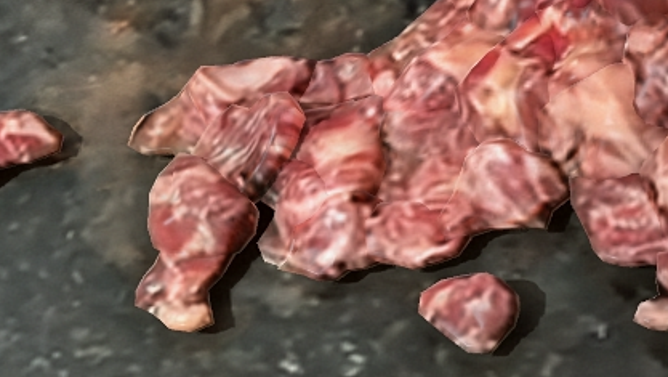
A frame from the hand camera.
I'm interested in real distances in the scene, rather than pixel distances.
Prompt: How far is point x=157, y=186 away from point x=463, y=127?
Response: Approximately 3.0 in.

Prompt: the depth at point x=193, y=235?
Response: Approximately 13.9 in.

Prompt: Tell me how far into the scene point x=463, y=127 sits, measured from the camera.
Response: Approximately 14.3 in.

Prompt: Is the gap between the camera and point x=441, y=64 smaller than 8.8 in? (yes/no)
Response: No.

Prompt: Depth of point x=308, y=72 from the viewer?
Response: Approximately 15.1 in.

